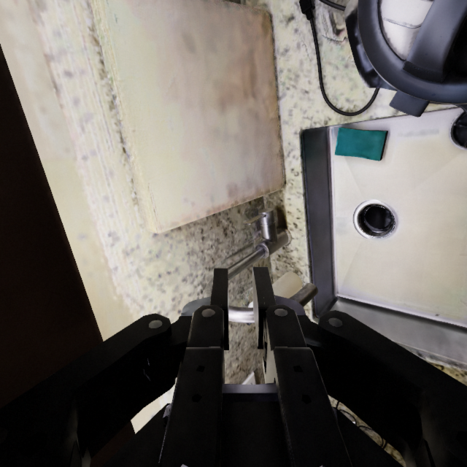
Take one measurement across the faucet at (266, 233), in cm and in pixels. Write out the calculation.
Actual size ≈ 8.0 cm
Endpoints: (260, 224), (277, 249)
Apparent size = √((277 − 260)² + (249 − 224)²) = 30 px
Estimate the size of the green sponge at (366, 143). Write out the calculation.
Actual size ≈ 11.4 cm
Endpoints: (337, 139), (385, 146)
Apparent size = √((385 − 337)² + (146 − 139)²) = 49 px
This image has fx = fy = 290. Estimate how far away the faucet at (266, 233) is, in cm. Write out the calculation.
Depth = focal length × actual size / apparent size = 290 × 8.0 / 30 = 77.3 cm
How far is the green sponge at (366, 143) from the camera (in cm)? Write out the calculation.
Depth = focal length × actual size / apparent size = 290 × 11.4 / 49 = 67.5 cm
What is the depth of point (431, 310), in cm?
75.6
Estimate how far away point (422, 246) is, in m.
0.72
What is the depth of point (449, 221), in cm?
66.7
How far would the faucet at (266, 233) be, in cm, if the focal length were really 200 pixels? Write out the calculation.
Depth = focal length × actual size / apparent size = 200 × 8.0 / 30 = 53.3 cm
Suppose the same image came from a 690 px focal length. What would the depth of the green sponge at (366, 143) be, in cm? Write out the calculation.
Depth = focal length × actual size / apparent size = 690 × 11.4 / 49 = 160.5 cm
